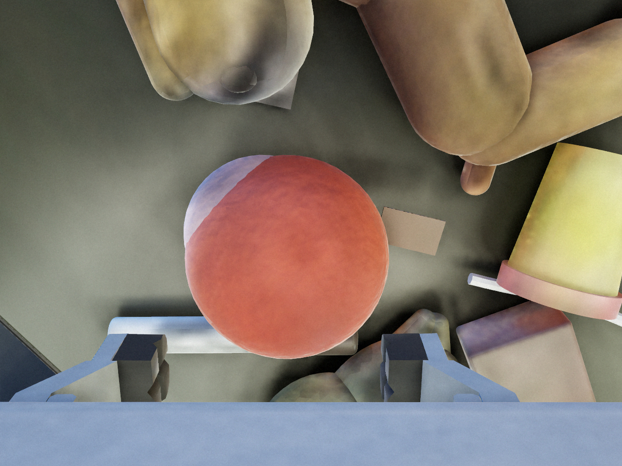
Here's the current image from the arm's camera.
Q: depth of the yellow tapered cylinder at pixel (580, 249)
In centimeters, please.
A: 23.7 cm
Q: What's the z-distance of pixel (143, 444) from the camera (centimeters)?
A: 11.3 cm
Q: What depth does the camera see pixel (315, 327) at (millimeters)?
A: 214 mm
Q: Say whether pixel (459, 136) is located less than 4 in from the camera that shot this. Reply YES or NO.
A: NO
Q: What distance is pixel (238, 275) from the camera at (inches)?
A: 8.2 in
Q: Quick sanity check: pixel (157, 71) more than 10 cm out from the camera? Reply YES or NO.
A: YES
